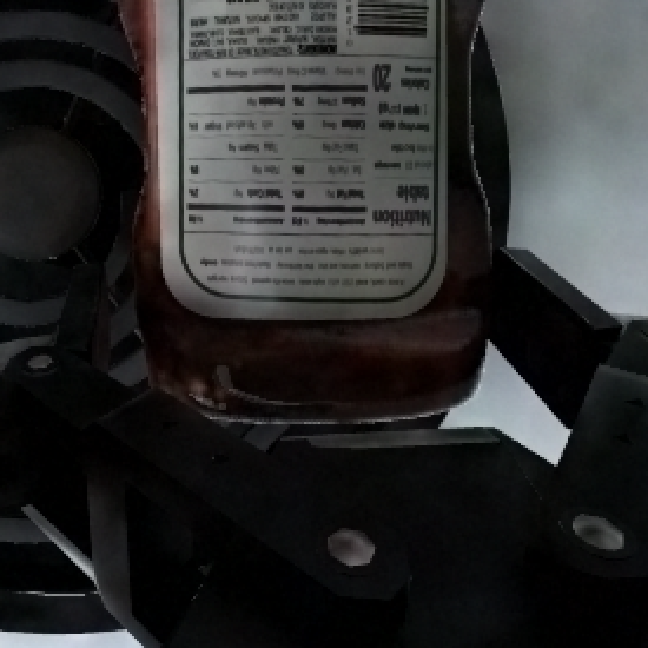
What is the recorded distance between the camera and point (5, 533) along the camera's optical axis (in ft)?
0.615

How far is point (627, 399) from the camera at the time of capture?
4.09 inches

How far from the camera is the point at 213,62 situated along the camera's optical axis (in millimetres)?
127

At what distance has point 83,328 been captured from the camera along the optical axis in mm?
121

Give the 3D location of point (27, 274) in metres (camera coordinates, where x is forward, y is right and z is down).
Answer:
(0.213, -0.095, -0.016)

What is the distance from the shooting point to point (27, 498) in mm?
109

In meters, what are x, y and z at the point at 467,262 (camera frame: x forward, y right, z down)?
(0.146, 0.027, -0.013)

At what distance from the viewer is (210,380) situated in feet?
0.444

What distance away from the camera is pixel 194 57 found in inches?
5.03

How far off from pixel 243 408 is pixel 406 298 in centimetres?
3.7

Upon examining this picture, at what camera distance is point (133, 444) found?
8.6 cm

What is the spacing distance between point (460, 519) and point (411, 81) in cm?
8.0

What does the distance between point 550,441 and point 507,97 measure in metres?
0.098
